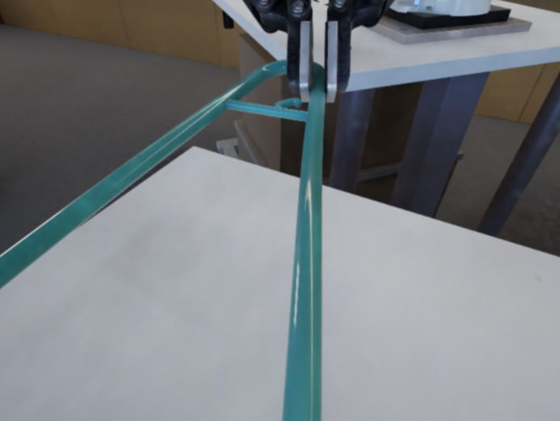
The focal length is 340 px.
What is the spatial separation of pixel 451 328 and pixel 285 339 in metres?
0.085

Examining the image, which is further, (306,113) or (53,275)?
(53,275)

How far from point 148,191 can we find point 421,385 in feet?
0.710

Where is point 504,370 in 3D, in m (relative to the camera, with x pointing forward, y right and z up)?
(0.161, 0.103, -0.073)

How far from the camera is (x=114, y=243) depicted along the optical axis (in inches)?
8.61

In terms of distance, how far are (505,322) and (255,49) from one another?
0.791 metres

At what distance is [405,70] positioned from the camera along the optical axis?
0.457m

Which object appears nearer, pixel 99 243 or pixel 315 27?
pixel 99 243

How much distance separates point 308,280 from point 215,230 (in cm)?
14.7

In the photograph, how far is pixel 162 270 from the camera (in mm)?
203

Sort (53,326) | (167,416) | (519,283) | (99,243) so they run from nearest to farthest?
(167,416)
(53,326)
(519,283)
(99,243)

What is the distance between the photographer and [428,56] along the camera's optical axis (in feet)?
1.584

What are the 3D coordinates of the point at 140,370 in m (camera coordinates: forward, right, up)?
(0.158, -0.065, -0.074)

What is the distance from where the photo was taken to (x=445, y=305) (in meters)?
0.187

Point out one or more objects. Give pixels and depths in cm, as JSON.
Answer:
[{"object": "green coat hanger", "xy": [301, 388], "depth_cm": 7.2}]

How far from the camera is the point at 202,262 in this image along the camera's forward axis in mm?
207

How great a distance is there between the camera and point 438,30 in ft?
1.760

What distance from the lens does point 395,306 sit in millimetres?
185
